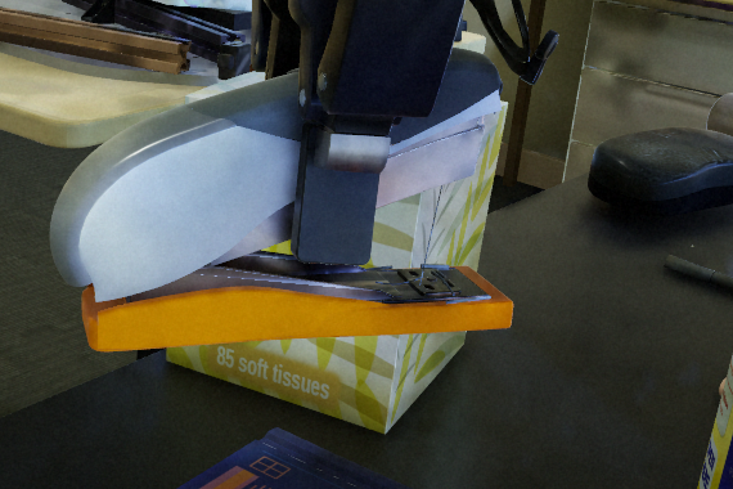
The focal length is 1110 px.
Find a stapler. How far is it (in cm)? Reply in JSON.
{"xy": [126, 211], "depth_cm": 29.2}
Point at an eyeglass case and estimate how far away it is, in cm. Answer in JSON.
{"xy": [646, 187], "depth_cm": 77.2}
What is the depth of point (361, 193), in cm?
30.0
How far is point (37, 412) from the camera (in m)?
0.47
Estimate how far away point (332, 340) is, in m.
0.48
